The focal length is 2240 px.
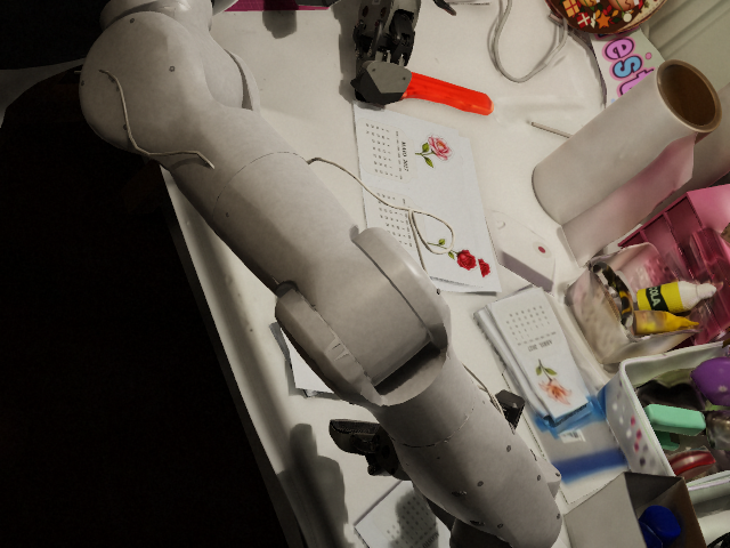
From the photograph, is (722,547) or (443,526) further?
(722,547)

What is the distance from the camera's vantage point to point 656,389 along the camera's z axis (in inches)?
97.30

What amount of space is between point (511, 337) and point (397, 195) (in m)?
0.199

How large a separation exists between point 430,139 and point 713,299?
0.369 metres

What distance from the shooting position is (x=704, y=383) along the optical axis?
8.208ft

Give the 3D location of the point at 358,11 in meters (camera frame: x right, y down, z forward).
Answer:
(-0.007, -0.293, 2.507)

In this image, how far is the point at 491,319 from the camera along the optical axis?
2432mm

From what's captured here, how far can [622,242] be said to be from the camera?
8.614 feet

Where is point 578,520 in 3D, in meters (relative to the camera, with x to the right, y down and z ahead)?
(0.223, 0.256, 2.332)

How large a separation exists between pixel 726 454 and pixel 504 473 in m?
0.755

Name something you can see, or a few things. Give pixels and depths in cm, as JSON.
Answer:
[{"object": "roll", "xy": [613, 192], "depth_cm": 253.6}, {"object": "orange utility knife", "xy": [434, 90], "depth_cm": 255.3}, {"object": "calendar cards", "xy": [525, 338], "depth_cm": 244.1}, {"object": "white tag", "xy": [510, 234], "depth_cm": 253.2}]

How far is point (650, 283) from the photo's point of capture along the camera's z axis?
258.9cm

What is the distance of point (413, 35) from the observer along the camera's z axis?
247.4 cm

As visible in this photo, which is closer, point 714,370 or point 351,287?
point 351,287

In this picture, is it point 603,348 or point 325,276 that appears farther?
point 603,348

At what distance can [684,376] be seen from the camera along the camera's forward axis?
2499mm

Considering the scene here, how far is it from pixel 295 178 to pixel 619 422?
2.628 feet

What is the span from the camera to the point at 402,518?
7.283 ft
